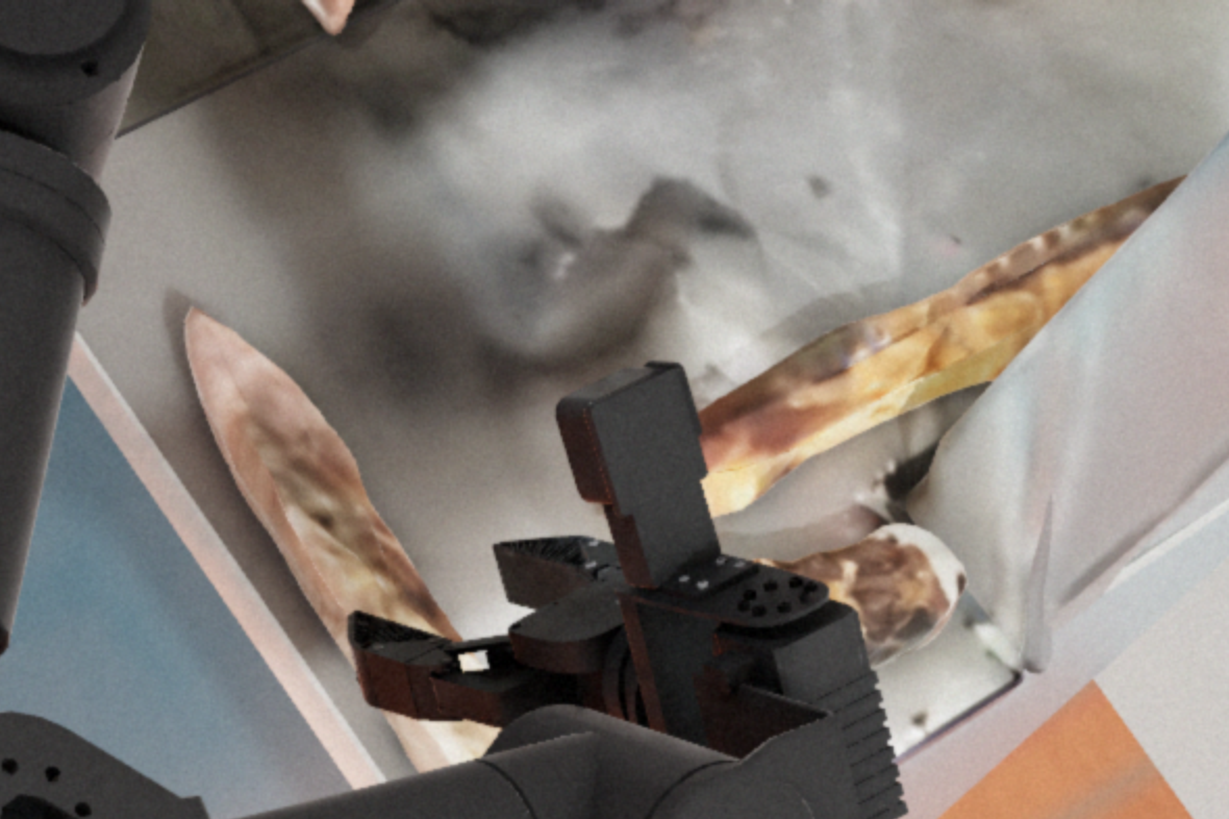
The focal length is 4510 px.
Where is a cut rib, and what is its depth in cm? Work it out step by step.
Pixel: (313, 461)
Endpoints: (258, 516), (353, 457)
Span in pixels = sqrt((353 - 258)^2 + (516 - 457)^2) = 112 px
Real span ≈ 4.8 cm
Depth = focal length * real span / span in pixels = 4510 * 4.8 / 112 = 193.3 cm
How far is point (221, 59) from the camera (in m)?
1.993
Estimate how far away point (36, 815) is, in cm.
144.8
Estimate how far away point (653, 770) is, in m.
1.562
